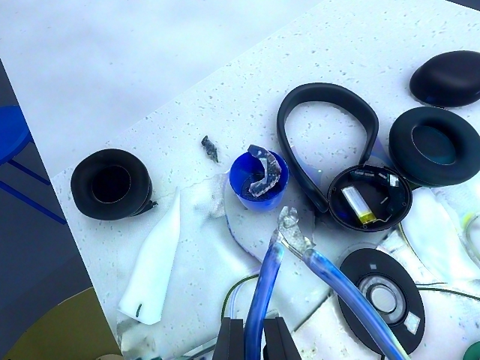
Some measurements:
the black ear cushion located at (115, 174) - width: 0.091 metres
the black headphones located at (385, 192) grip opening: 0.103 metres
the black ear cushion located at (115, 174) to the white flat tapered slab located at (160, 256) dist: 0.120 metres
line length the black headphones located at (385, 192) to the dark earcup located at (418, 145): 0.065 metres
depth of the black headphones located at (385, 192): 0.268 metres
